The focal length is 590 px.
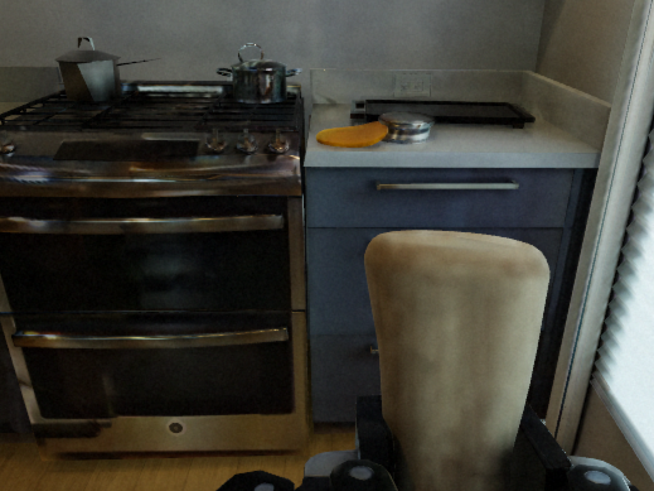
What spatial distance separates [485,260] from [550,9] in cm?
194.9

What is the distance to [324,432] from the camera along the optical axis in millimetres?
1803

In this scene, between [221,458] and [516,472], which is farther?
[221,458]

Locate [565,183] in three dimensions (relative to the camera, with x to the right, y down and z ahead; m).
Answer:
(0.579, -0.149, 1.422)

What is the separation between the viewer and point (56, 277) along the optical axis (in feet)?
4.658

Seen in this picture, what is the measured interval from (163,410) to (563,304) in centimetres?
111.2

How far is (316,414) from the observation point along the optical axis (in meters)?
1.686

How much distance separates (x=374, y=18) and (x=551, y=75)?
56.4 cm

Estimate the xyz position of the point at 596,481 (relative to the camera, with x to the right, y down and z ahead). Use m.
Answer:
(0.052, 0.046, 0.109)

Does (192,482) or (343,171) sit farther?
(192,482)

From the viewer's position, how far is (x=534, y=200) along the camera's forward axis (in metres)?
1.437

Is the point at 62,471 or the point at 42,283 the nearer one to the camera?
the point at 42,283

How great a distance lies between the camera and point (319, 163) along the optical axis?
137.5cm

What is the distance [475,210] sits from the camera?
4.739 feet

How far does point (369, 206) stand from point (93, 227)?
62.6 cm

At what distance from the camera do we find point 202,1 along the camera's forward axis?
6.058 ft

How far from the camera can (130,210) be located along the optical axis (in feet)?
4.459
